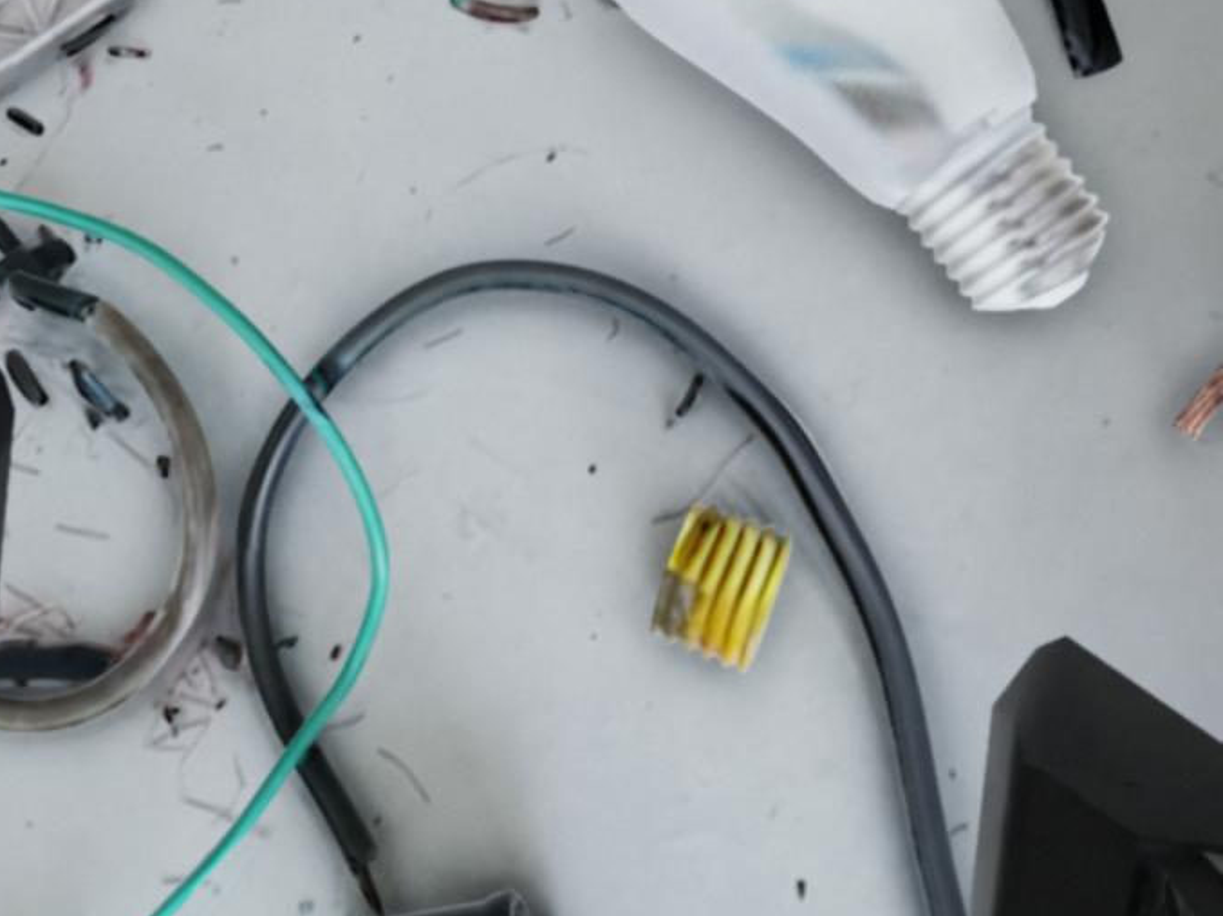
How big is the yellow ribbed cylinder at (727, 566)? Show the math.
Physical size ≈ 2.5 cm
Endpoints: (697, 648), (745, 520)
Size in pixels = √((745 − 697)² + (648 − 520)²) = 137 px
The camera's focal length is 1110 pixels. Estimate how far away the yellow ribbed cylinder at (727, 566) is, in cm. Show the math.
Distance = focal length × physical size ÷ size in pixels = 1110 × 2.5 ÷ 137 = 20.3 cm
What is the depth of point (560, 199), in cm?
23.7
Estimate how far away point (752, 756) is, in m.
0.218
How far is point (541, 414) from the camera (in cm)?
23.4
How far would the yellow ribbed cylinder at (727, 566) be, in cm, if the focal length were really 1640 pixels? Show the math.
Distance = focal length × physical size ÷ size in pixels = 1640 × 2.5 ÷ 137 = 29.9 cm
